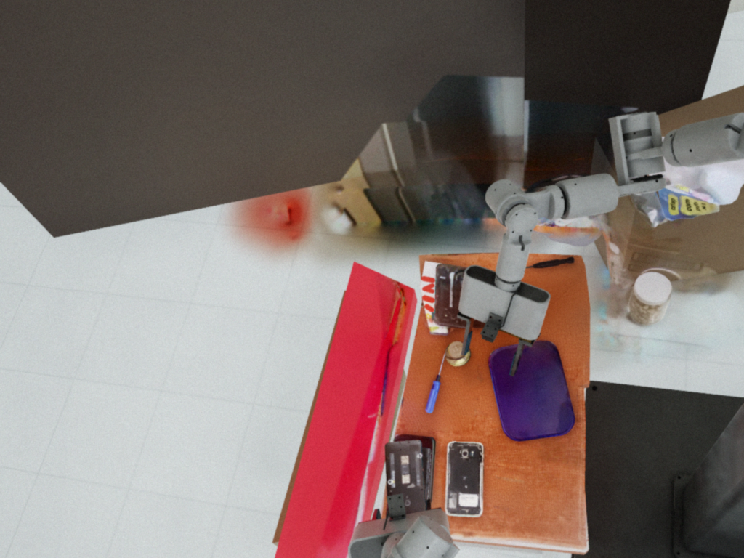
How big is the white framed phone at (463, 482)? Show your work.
Physical size ≈ 14.2 cm
Edge pixels: (463, 516), (465, 441)
Apparent size = √((465 - 463)² + (516 - 441)²) = 75 px
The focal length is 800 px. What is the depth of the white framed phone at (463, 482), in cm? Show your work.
Depth = focal length · physical size / apparent size = 800 · 14.2 / 75 = 151.5 cm
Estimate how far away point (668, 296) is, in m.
2.103
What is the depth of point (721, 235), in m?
2.067
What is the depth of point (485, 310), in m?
1.496
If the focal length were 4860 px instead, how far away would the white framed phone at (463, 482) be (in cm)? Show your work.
Depth = focal length · physical size / apparent size = 4860 · 14.2 / 75 = 920.2 cm
